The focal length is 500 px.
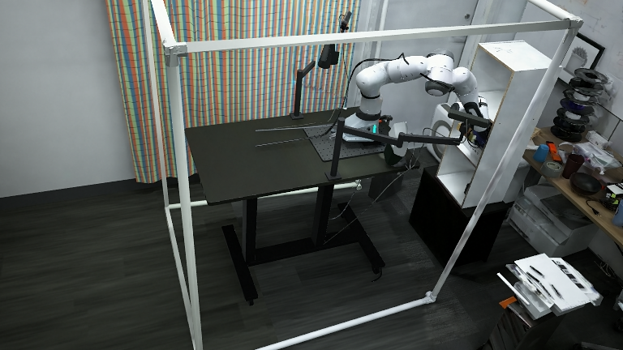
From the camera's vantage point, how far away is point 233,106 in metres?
3.31

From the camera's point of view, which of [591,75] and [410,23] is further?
[410,23]

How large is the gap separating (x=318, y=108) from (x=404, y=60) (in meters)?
1.32

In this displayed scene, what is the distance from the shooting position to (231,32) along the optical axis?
9.781 feet

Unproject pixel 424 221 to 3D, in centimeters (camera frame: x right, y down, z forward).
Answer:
(76.0, 31.3, 336.9)

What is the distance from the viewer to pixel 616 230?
261.6 centimetres

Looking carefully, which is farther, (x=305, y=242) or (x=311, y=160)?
(x=305, y=242)

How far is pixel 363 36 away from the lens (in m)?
1.50

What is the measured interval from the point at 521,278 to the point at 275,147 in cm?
136.6

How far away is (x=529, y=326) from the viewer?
93.41 inches

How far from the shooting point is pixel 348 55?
132.51 inches

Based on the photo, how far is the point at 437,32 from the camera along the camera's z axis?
5.193 feet

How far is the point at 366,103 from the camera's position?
253.8 centimetres

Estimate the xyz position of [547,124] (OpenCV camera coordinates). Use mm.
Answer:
(1745, -374, 3704)

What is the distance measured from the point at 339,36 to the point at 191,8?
1.61m

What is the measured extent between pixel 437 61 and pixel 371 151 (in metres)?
0.60

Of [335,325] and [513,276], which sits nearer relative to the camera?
[335,325]

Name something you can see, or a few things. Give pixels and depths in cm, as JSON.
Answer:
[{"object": "dark red cup", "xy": [574, 160], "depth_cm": 291.0}, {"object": "filament spool", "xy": [592, 78], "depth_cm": 312.0}, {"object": "plastic bag", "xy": [595, 160], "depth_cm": 292.7}]
